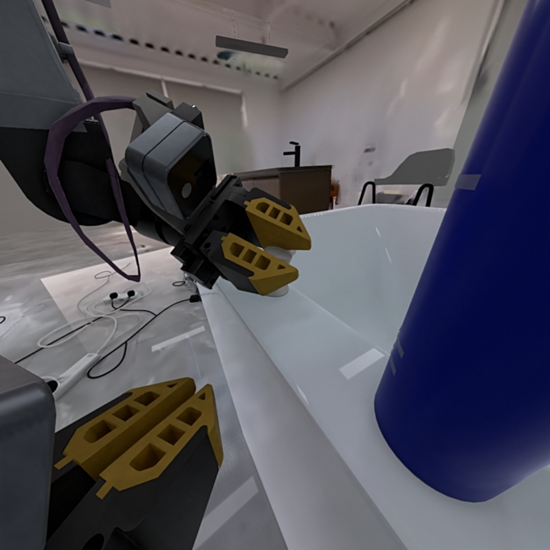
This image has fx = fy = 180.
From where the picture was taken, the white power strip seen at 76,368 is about 725 mm away.
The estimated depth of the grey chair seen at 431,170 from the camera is 1318 mm.
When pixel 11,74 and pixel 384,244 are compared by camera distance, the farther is pixel 384,244.
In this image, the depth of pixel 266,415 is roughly 177 mm.
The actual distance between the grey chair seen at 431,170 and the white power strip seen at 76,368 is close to 2310 mm.
